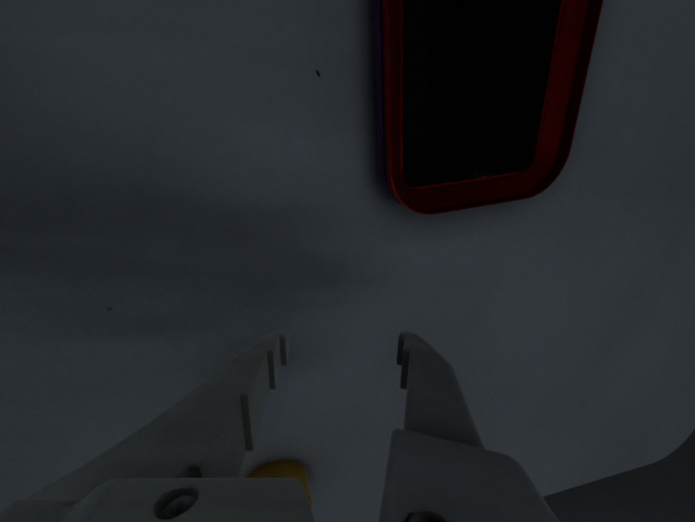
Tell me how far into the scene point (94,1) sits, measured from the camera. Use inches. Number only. 3.3
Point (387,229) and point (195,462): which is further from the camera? point (387,229)
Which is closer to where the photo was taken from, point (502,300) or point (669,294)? point (502,300)
